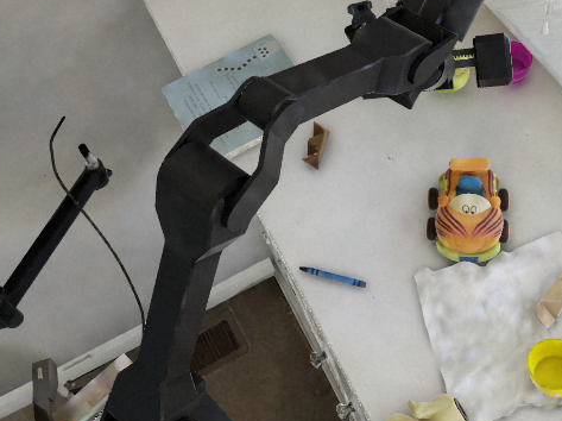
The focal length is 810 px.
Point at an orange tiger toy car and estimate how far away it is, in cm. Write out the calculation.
Pixel: (468, 232)
Opposite edges: (468, 158), (468, 261)
Size in pixels = 261 - 158 = 103 px
Actual size: about 12.3 cm
Depth = focal length * actual size / size in pixels = 810 * 12.3 / 103 = 96.7 cm
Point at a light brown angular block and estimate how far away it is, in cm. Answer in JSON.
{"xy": [561, 291], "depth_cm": 89.8}
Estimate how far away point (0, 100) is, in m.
1.37
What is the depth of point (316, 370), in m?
2.02
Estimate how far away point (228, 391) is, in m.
2.02
